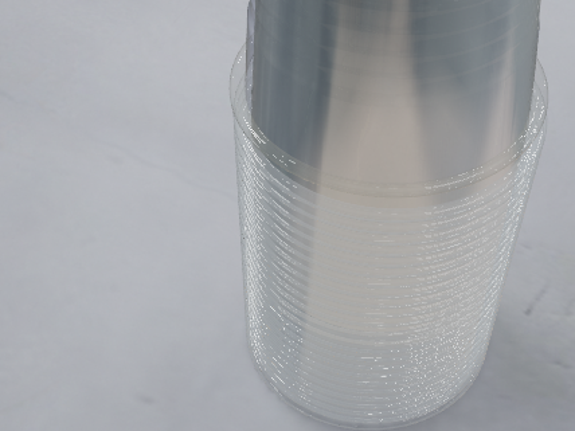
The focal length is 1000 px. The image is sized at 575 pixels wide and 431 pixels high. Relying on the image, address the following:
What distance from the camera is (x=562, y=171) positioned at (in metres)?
0.338

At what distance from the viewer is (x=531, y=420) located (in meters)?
0.270

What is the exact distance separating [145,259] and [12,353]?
0.164ft

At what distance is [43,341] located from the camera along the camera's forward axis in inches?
11.51

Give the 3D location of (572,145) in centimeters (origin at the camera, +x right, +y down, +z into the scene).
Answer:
(10.0, -2.4, 34.6)

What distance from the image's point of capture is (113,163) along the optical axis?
345 millimetres

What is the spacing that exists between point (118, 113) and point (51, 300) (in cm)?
8.7

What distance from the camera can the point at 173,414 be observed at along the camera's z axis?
0.274 m

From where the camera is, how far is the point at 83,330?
0.967 feet

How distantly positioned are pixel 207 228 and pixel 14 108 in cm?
9.6

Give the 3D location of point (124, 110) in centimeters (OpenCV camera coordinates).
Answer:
(-5.9, -3.8, 36.4)

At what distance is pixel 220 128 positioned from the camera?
1.169 feet

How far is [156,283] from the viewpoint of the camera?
0.307 m

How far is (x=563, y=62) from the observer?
37.9cm

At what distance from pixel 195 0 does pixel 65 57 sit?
0.060 meters

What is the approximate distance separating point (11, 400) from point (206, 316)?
60 mm

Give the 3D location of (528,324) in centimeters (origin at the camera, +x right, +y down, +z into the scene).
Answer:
(7.1, 3.2, 29.3)

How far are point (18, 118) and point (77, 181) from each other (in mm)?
42
